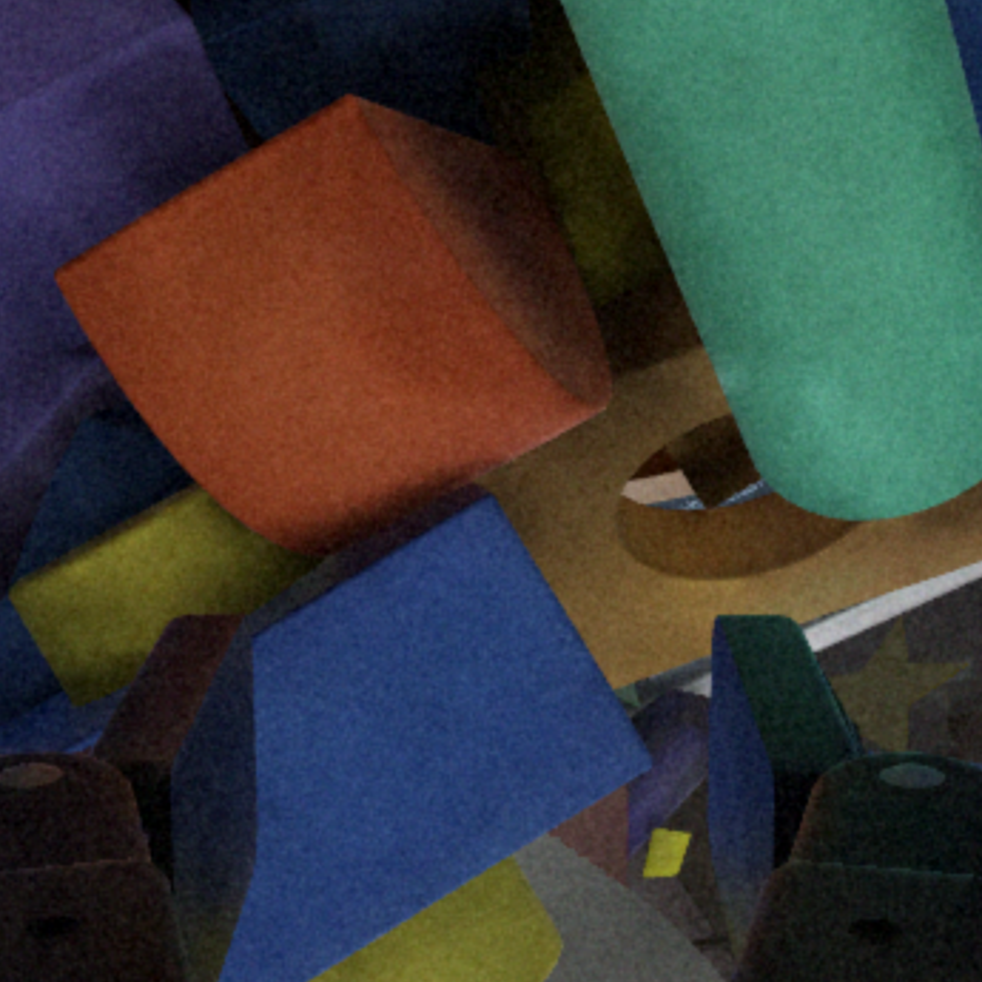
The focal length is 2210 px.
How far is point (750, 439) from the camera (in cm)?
25.1
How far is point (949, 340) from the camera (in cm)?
23.2
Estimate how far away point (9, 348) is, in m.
0.255
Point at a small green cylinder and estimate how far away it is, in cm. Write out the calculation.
Position in the image: (849, 379)
Endpoints: (636, 184), (970, 95)
Size in pixels = sqrt((970 - 636)**2 + (184 - 95)**2) = 346 px
Real size ~ 3.4 cm
Depth = focal length * real size / size in pixels = 2210 * 3.4 / 346 = 21.7 cm
